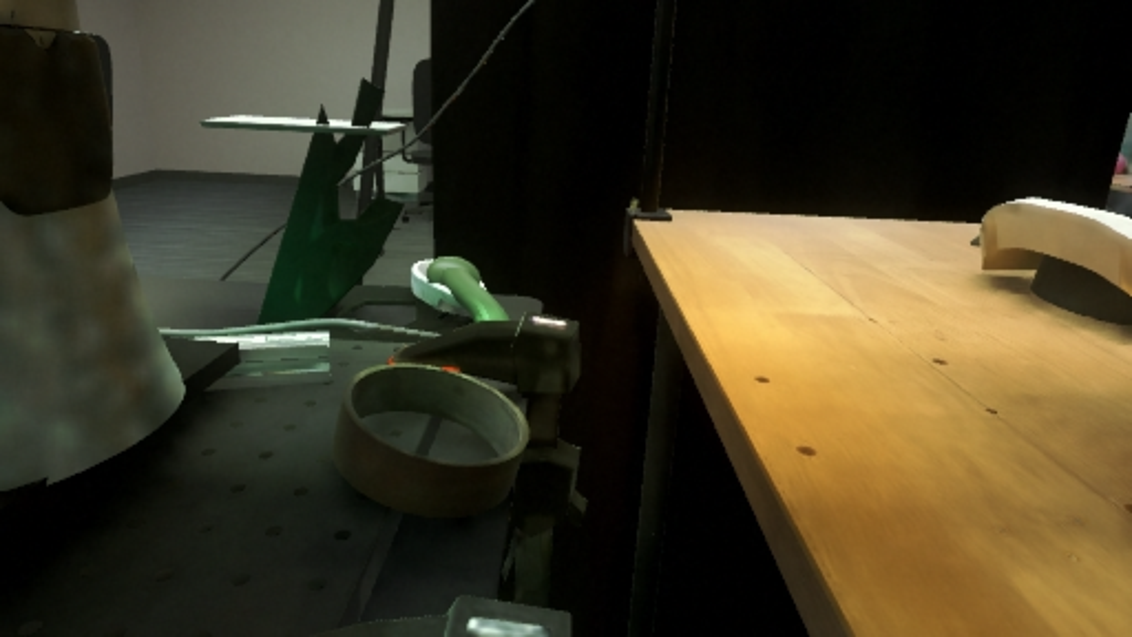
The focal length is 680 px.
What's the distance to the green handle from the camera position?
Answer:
0.503 m
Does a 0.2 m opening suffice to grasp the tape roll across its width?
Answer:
yes
